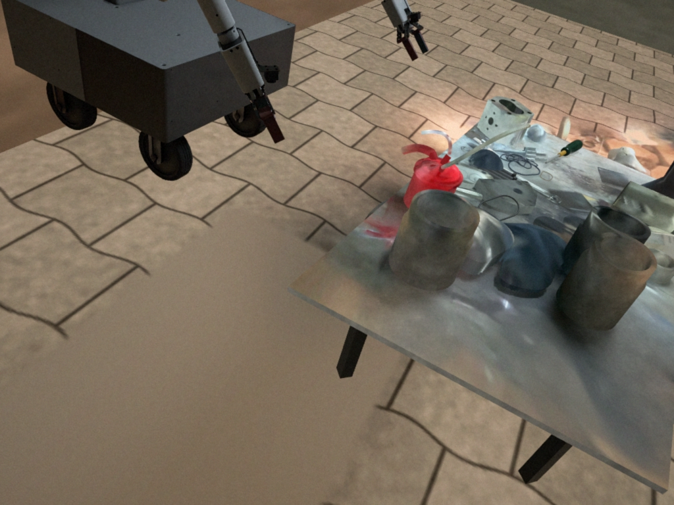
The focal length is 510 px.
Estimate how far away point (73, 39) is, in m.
1.260
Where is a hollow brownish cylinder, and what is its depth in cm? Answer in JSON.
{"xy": [608, 283], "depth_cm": 83.2}
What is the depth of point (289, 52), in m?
1.591
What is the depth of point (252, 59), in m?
0.860
